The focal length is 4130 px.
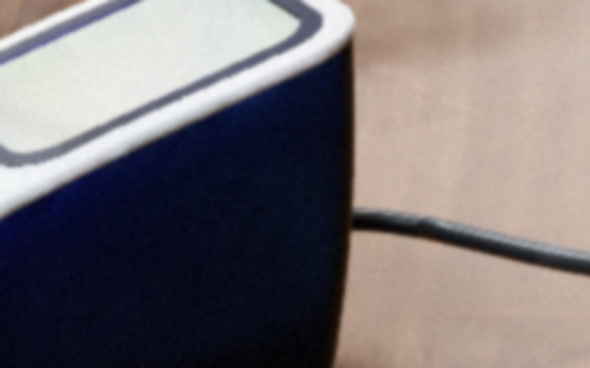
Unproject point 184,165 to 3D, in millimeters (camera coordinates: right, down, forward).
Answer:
(-24, -4, 913)

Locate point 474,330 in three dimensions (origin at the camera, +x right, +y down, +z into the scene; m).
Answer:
(0.043, 0.035, 1.000)

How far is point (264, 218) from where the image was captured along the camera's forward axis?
3.035 feet

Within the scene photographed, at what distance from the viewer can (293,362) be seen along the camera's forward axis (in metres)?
0.944

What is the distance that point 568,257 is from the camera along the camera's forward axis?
94.5 centimetres

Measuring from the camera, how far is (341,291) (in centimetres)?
94.6

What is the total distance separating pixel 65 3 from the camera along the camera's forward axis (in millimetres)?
1285

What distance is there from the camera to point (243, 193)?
3.021 feet

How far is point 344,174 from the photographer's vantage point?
933 millimetres

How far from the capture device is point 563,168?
1.127 metres

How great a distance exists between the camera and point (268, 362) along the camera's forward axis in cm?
94.1

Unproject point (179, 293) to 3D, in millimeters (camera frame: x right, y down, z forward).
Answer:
(-26, 24, 923)
